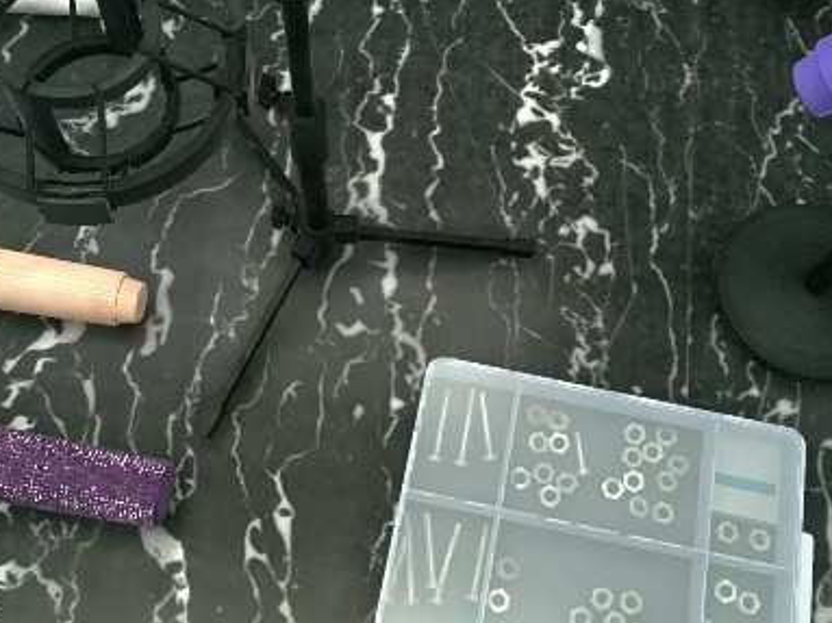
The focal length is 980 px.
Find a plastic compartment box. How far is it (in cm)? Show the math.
Pixel: (589, 480)
Opposite edges: (400, 500), (811, 584)
Span in the image = sqrt((811 - 400)**2 + (584 - 500)**2) = 419 px
True span ~ 21.9 cm
Depth = focal length * true span / span in the image = 980 * 21.9 / 419 = 51.2 cm
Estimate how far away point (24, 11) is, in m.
0.616
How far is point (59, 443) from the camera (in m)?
0.493
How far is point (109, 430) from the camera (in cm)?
52.7
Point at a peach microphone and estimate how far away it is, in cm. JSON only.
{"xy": [64, 296], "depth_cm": 52.4}
